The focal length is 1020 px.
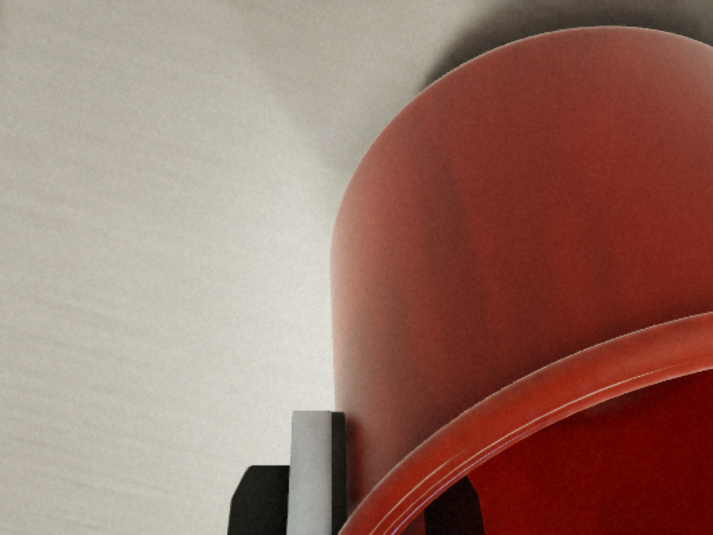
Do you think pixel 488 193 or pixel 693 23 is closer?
pixel 488 193

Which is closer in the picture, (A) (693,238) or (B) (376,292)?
(A) (693,238)

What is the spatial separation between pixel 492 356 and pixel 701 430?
0.095 meters

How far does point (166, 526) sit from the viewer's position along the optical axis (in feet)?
0.756

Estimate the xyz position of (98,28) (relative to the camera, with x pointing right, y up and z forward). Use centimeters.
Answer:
(-4.2, 3.8, 16.4)

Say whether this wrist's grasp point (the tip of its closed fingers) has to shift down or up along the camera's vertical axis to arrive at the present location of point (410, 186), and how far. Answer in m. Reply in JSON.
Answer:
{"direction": "up", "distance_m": 0.035}

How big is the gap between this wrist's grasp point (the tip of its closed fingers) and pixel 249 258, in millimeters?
67

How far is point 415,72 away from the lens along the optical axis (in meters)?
0.170

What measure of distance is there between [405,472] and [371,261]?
0.155ft

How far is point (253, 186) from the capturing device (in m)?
0.181

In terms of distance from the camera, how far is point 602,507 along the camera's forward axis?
17.6cm

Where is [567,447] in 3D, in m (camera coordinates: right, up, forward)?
(0.039, -0.033, 0.188)

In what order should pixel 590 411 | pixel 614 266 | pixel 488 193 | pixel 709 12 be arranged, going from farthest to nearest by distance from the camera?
pixel 590 411, pixel 709 12, pixel 488 193, pixel 614 266

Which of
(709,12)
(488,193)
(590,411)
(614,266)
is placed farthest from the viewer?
(590,411)

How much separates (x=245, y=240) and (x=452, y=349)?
0.089m

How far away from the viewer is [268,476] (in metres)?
0.121

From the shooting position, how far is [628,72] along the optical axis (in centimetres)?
13.4

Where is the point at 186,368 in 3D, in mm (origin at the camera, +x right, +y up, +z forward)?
(-34, -20, 205)

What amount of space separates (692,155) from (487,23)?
6.0cm

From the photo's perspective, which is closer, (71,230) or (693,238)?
(693,238)

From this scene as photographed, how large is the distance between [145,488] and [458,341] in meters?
0.138

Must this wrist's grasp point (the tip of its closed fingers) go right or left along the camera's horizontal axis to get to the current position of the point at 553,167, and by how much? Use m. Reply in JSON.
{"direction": "right", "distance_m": 0.023}

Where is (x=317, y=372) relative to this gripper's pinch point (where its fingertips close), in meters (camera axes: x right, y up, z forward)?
(-0.008, 0.003, 0.075)

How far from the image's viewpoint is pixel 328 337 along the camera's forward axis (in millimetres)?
201

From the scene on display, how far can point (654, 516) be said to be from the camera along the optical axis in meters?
0.172

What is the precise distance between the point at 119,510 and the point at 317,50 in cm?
11.8

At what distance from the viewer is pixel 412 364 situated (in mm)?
110
